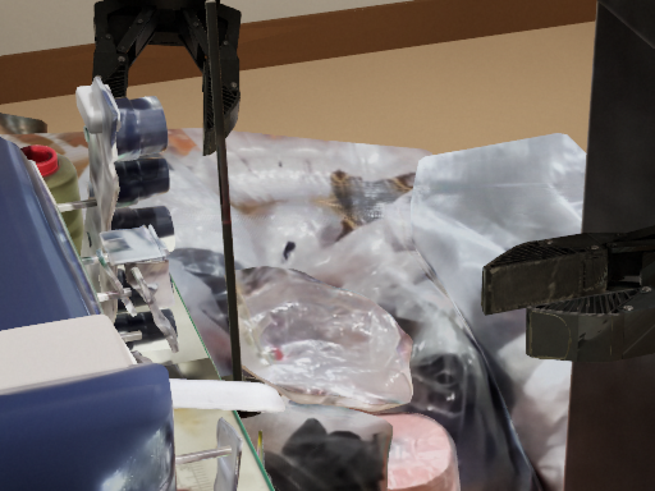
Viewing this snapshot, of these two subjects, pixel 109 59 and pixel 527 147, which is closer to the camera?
pixel 109 59

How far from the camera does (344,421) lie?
146.9 cm

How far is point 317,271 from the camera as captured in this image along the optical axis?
209.9 cm

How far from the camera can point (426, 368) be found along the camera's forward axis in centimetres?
192.0

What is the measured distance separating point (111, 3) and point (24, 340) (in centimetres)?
75.8

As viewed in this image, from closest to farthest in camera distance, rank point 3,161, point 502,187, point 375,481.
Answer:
point 3,161 → point 375,481 → point 502,187

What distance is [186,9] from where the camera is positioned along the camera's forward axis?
4.897 feet

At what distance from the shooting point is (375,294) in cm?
201.1

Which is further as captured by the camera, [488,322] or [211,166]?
[211,166]

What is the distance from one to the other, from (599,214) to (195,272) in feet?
2.502

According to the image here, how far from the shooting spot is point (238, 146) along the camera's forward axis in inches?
89.99

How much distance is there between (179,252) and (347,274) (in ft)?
0.564

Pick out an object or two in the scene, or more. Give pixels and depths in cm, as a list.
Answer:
- white lever (232, 391): 97.3 cm

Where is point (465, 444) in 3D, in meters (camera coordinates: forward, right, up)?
(1.960, 0.131, -0.189)

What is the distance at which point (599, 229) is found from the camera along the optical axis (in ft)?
4.332

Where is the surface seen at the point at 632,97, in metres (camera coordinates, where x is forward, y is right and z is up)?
(1.243, 0.184, 0.089)

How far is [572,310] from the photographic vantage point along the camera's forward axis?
1.006 metres

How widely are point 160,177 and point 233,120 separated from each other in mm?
431
